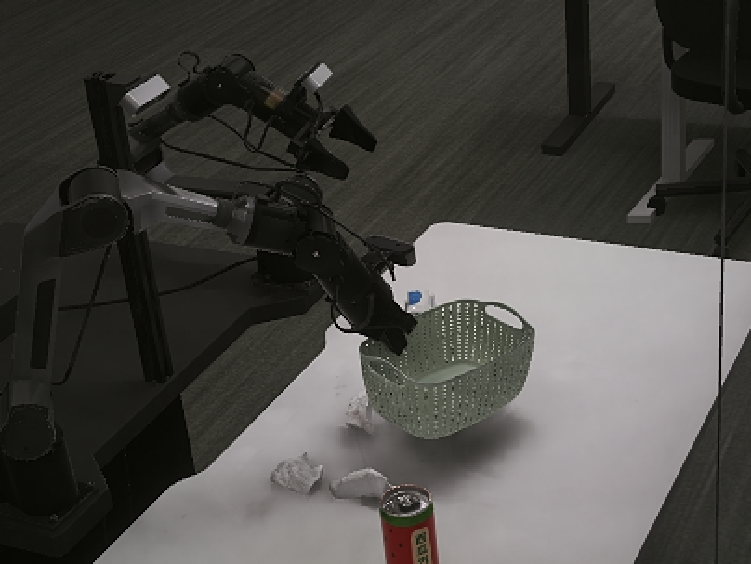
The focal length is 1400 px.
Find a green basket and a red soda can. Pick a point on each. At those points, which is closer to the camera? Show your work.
Green basket: at (421, 397), depth ≈ 167.8 cm
Red soda can: at (408, 512), depth ≈ 145.6 cm
Depths: 145.6 < 167.8
Closer: red soda can
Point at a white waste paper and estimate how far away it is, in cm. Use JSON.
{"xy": [365, 486], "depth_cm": 170.3}
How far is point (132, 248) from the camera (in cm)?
184.9
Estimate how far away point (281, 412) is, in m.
1.90
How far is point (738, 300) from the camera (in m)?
2.09
